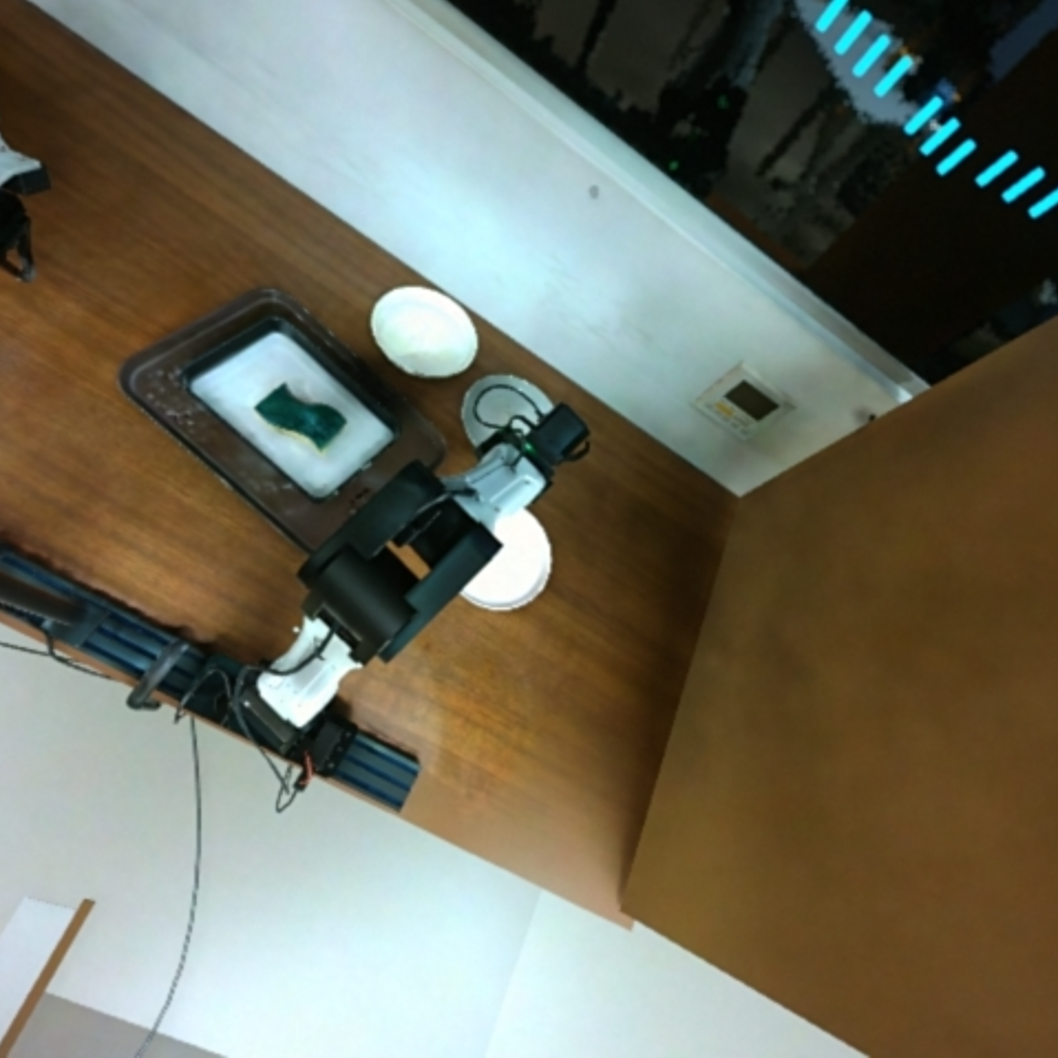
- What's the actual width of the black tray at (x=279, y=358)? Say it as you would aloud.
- Twenty-seven centimetres.
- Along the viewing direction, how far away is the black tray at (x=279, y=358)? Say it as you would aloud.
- Eighty-three centimetres.
